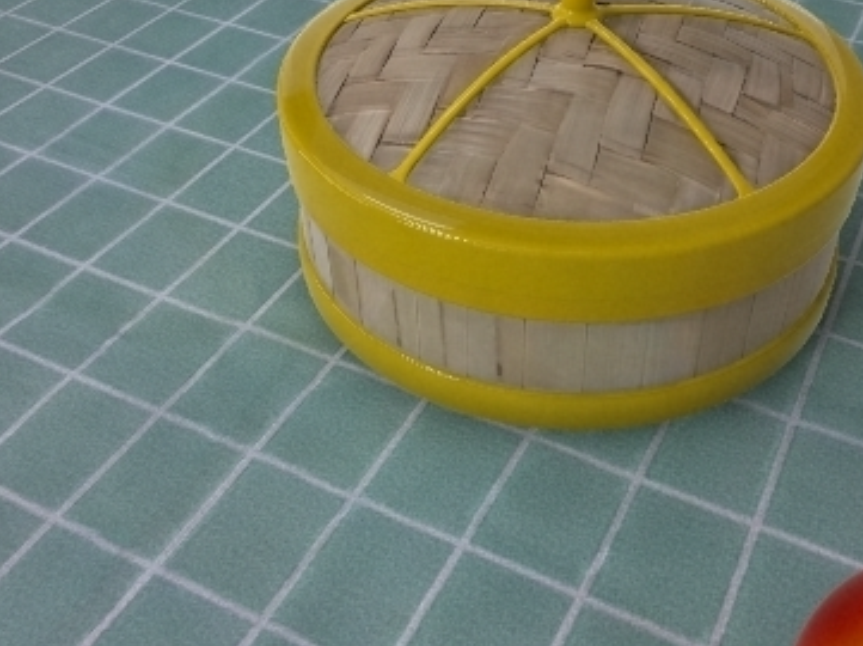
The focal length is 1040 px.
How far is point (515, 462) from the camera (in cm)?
33.9
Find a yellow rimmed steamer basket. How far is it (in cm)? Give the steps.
Position in the image: (493, 376)
Opposite edges: (311, 294), (819, 318)
Apparent span = √((819 - 311)² + (318 - 294)²) = 509 px
Actual span ≈ 18.4 cm
Distance from the camera = focal length × actual span / apparent span = 1040 × 18.4 / 509 = 37.6 cm
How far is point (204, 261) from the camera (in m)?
0.42
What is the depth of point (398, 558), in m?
0.31
